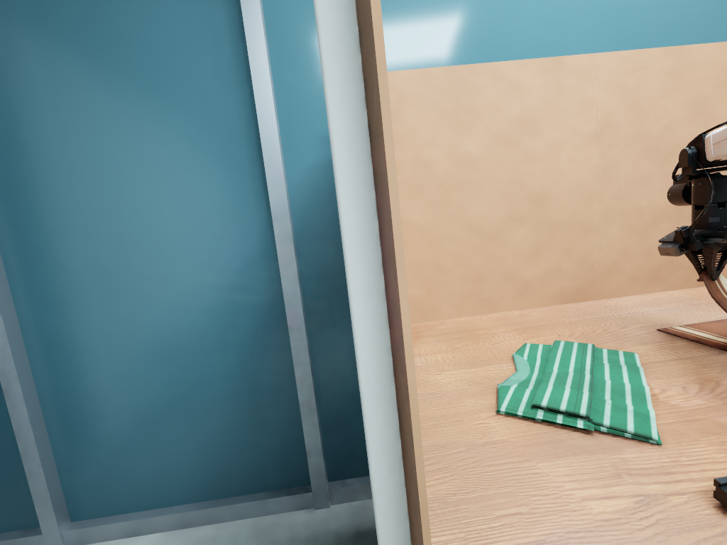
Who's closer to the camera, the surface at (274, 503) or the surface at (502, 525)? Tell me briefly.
Should be the surface at (502, 525).
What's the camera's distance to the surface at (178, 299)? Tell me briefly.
I'd estimate 1175 millimeters.
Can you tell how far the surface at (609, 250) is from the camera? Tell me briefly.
1076 millimeters from the camera.
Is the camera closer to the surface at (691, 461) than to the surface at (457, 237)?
yes
